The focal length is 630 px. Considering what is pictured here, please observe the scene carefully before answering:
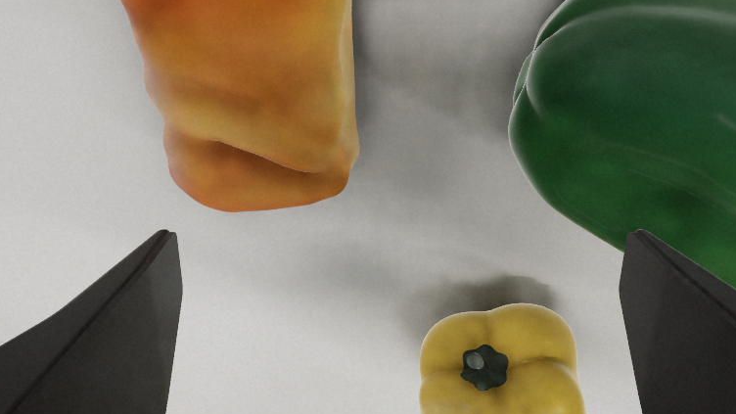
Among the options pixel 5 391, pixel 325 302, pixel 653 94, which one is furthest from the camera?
pixel 325 302

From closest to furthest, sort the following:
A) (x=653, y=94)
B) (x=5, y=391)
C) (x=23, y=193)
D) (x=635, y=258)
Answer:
(x=5, y=391) → (x=635, y=258) → (x=653, y=94) → (x=23, y=193)

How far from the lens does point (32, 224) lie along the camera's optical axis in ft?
0.843

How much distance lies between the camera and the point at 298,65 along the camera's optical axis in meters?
0.160

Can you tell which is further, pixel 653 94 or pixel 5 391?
pixel 653 94

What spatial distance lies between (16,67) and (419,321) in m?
0.191

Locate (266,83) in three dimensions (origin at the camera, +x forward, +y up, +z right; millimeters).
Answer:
(163, 32, -26)

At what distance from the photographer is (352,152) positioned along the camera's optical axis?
0.666ft

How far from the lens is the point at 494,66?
203 millimetres

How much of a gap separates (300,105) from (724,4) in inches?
4.29

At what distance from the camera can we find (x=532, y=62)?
0.548ft

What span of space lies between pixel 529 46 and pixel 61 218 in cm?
19.3

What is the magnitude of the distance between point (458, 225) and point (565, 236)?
0.043 meters

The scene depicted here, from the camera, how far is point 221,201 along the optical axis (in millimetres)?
193

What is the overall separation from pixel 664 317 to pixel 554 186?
0.269ft

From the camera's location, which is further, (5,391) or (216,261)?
(216,261)

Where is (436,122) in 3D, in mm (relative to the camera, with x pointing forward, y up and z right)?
(218, 29, 24)

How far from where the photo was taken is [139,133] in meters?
0.225

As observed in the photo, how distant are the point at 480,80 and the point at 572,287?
4.44 inches

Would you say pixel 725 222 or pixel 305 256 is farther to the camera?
pixel 305 256

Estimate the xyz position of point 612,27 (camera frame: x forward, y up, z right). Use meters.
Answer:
(0.153, 0.043, 0.059)

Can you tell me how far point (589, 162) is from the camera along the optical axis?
16.1cm

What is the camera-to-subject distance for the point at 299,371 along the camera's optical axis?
0.321 meters
